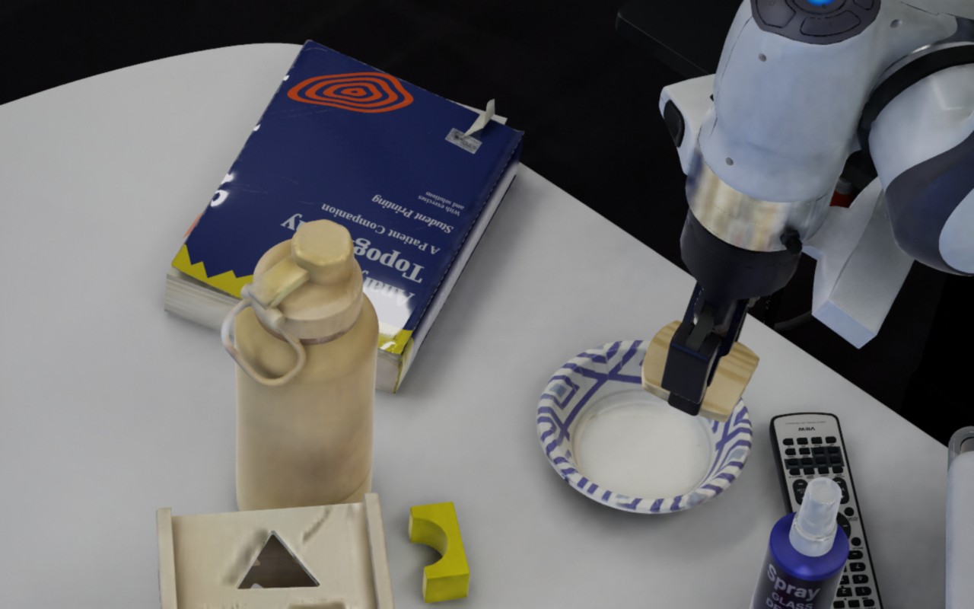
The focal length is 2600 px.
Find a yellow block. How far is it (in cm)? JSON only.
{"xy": [446, 537], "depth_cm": 174.6}
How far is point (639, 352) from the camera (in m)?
1.851
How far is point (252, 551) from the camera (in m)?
1.605
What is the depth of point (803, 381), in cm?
189.1
